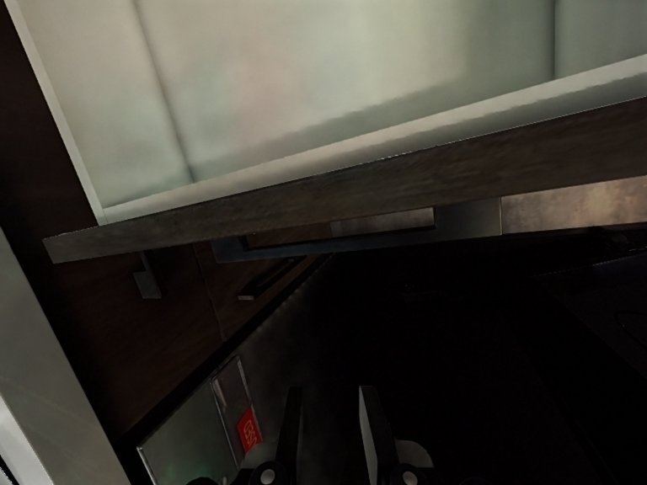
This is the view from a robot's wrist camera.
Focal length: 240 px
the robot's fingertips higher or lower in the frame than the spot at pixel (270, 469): higher
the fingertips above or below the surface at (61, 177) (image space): below
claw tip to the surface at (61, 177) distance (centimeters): 31.1
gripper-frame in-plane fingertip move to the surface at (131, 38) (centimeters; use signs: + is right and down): (-17.3, -24.6)
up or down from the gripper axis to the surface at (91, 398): down
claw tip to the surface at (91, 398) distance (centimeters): 26.3
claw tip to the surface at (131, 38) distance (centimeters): 32.5
